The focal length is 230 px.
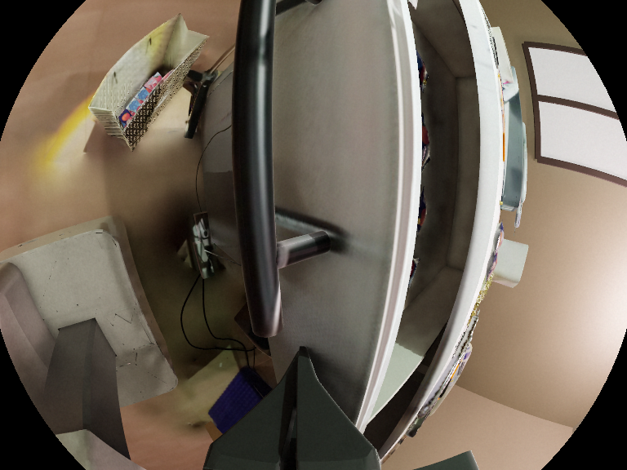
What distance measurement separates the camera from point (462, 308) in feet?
0.542

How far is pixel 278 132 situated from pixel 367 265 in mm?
61

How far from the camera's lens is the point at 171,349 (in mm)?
676

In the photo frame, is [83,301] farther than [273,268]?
Yes

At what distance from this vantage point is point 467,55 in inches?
8.35

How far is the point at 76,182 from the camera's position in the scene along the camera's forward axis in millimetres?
374

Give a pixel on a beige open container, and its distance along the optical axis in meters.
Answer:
(160, 43), 0.291 meters

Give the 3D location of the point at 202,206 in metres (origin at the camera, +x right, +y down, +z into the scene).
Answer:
(-0.367, -0.096, 0.682)

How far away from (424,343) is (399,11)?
0.947ft

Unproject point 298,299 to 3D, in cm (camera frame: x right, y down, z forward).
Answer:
(-0.7, 2.9, 10.0)

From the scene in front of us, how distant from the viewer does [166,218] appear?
0.607 metres

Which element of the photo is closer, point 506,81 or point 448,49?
point 506,81

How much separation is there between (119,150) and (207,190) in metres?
0.318

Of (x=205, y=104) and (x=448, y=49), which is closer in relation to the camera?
(x=448, y=49)

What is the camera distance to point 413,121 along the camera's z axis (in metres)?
0.053

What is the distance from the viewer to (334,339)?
8.7 cm

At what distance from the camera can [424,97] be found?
0.212 meters

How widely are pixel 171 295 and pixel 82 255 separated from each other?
411mm
